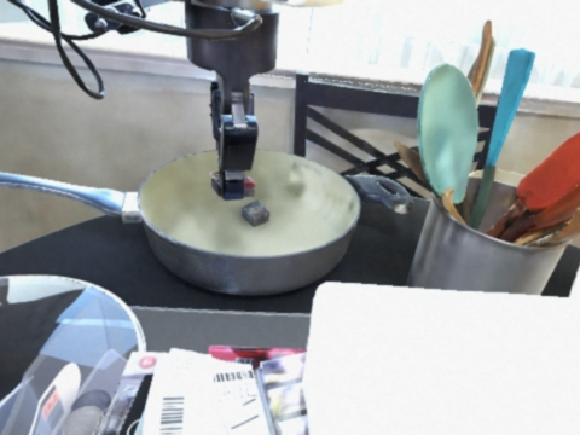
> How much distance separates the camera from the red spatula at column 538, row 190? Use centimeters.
38.5 centimeters.
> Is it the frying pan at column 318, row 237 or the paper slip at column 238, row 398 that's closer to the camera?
The paper slip.
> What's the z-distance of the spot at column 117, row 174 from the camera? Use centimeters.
102.5 centimeters.
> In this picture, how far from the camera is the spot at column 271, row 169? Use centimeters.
65.1 centimeters.
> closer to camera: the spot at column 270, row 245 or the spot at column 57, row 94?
The spot at column 270, row 245.
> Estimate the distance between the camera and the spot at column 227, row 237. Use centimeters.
55.4 centimeters.
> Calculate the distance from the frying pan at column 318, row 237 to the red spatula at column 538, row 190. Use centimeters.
28.1 centimeters.
